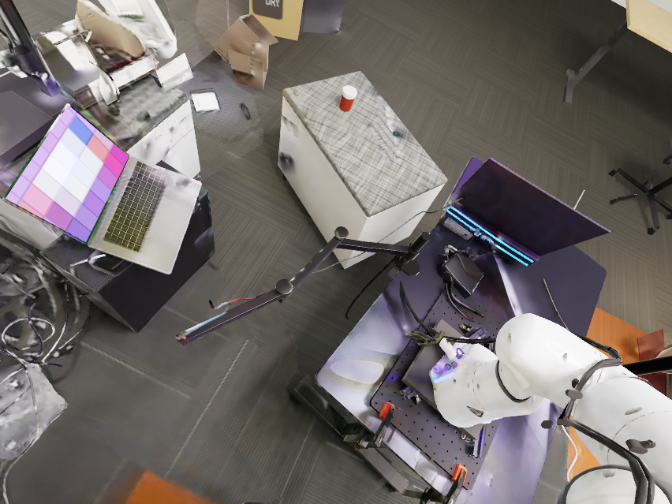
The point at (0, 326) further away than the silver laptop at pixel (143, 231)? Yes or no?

yes

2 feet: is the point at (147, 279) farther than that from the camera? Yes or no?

yes

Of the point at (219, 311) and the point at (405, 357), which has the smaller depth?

the point at (405, 357)

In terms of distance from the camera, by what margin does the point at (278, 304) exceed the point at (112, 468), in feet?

1.5 feet

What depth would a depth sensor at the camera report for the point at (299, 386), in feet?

4.8 feet

